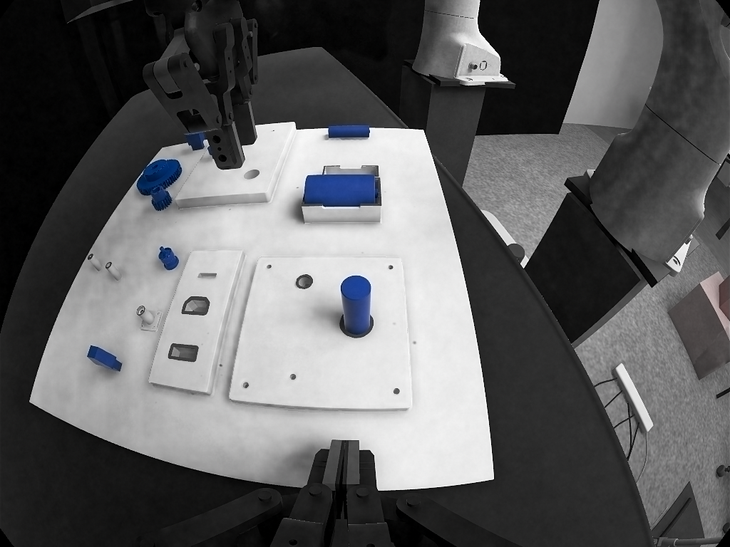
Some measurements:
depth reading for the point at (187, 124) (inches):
5.9
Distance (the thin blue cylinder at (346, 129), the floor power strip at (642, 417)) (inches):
54.3
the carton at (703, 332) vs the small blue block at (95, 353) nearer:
small blue block
